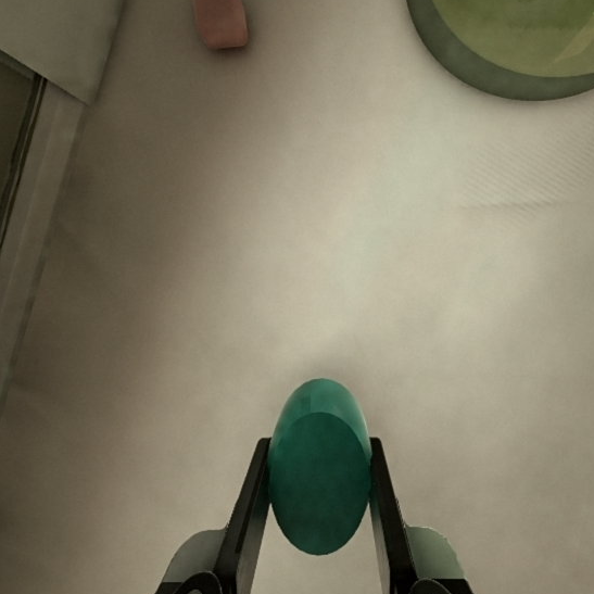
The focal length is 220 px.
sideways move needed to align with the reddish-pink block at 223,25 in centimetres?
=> Relative to the jaws, the side-to-side position of the reddish-pink block at 223,25 is 4.6 cm to the left.
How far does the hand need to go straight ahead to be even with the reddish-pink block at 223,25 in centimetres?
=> Ignoring sideways offset, the reddish-pink block at 223,25 is ahead of the fingertips along the gripper's axis by 3.9 cm.
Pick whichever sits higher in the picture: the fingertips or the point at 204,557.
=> The fingertips are higher in the picture.
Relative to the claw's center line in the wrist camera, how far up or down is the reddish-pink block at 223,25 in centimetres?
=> According to the wrist camera, the reddish-pink block at 223,25 sits relative to the claw's center line at 18.8 cm up.
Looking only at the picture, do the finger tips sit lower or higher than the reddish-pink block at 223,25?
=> The finger tips are lower in the picture.
